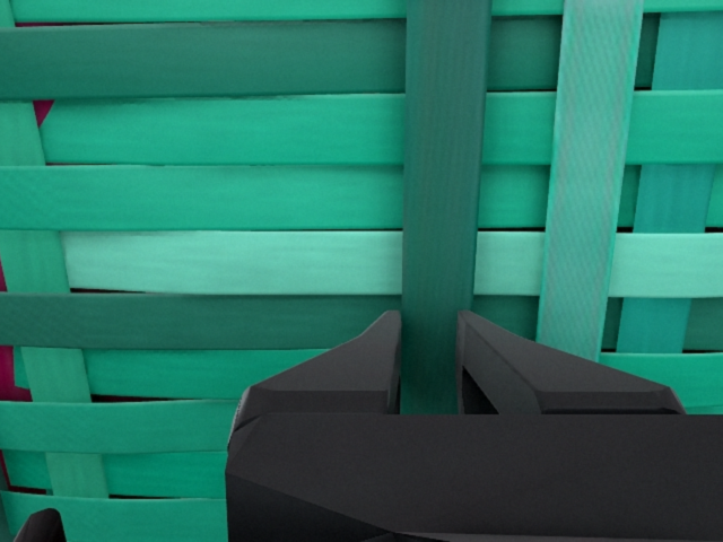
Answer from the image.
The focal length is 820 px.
Depth reading at the green strip located at [607, 44]? Tell me briefly.
Depth: 16.3cm.

Please tell me the depth of the surface at [210, 433] as seen from the camera. Tell me briefly.
Maybe 21.8cm.

I need to know which of the surface at [604, 103] and the surface at [54, 244] is farther from the camera. Tell me briefly.
Farther: the surface at [54, 244]

Compare the depth of the surface at [321, 387] and the surface at [524, 69]; which is closer to the camera? Tell me briefly.
The surface at [321, 387], it seems.

What depth would a depth sensor at the camera report for the surface at [37, 216]? Answer in a sentence.
It's about 19.5cm away.

Let me know the depth of the surface at [336, 217]. Tell me briefly.
About 18.9cm.

distance the green strip located at [607, 44] and the surface at [336, 217]
Tell me briefly.
6.9cm or so.

